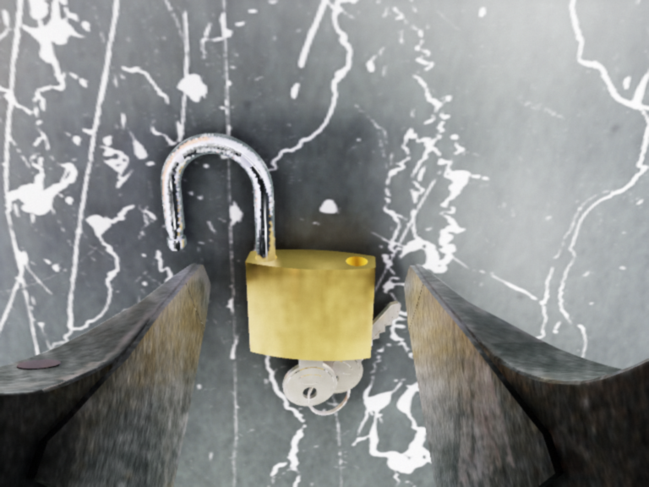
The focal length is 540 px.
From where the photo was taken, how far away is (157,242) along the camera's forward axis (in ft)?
0.520

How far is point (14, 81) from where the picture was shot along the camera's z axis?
5.46 inches

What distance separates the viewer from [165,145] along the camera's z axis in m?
0.146

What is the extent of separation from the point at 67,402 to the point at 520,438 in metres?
0.061

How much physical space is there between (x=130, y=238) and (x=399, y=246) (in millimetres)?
79

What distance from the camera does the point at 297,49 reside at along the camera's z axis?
13.7 cm

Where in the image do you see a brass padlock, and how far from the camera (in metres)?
[314,304], 0.151 metres

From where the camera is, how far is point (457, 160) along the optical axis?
0.493 ft

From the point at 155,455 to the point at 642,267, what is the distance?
0.148 metres

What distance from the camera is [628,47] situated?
0.139 meters

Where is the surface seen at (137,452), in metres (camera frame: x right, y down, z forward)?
(-0.035, 0.039, 0.101)

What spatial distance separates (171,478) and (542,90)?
0.134m

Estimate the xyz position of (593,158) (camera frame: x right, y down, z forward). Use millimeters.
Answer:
(75, -24, 151)

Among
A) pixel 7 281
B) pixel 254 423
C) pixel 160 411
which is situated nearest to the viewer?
pixel 160 411

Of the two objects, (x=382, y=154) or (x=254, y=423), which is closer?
(x=382, y=154)

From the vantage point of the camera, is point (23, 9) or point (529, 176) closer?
point (23, 9)

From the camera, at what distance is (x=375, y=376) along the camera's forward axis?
181 millimetres

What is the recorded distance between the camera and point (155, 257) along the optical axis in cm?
16.0
